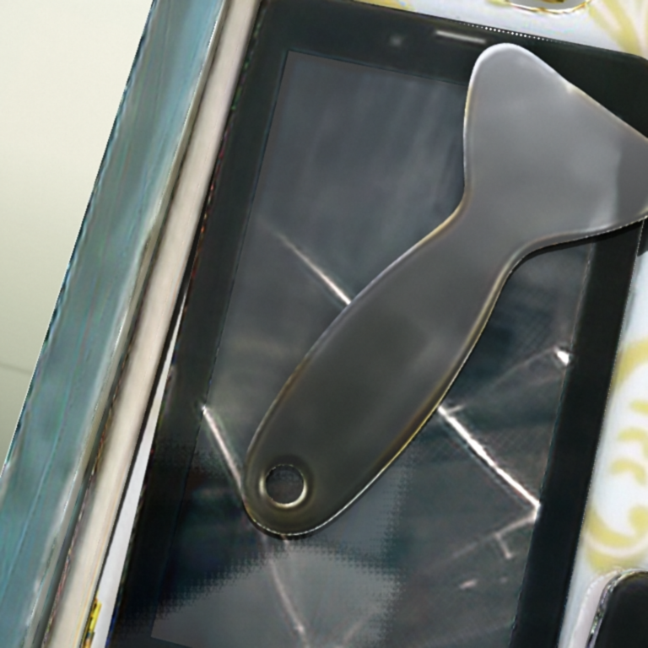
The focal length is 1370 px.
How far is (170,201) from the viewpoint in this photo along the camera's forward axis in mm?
358

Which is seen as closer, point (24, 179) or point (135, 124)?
point (135, 124)

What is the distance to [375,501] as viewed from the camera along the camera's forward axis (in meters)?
0.349

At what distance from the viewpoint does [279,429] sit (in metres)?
0.350

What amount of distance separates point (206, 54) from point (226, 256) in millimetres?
52

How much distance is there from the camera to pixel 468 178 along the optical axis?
35.4 cm

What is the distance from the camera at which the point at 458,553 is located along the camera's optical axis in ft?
1.134

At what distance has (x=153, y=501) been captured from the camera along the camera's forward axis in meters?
0.353

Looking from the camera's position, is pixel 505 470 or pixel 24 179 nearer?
pixel 505 470

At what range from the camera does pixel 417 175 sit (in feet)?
1.172

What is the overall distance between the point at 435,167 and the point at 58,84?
1.862 ft

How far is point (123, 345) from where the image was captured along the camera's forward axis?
0.353 metres

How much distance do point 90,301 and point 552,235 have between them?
4.68 inches

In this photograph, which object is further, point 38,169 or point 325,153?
point 38,169

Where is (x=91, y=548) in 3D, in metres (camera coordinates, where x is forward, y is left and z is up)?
(0.356, 0.060, -0.058)

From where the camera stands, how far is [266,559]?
1.145ft

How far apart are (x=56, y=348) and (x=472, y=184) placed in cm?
11.4

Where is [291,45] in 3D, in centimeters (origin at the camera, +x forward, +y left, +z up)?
(36.4, 0.9, 7.4)

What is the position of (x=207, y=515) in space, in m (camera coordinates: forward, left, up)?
(0.352, 0.030, -0.049)

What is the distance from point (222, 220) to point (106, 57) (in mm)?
547

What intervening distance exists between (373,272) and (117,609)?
0.108 metres
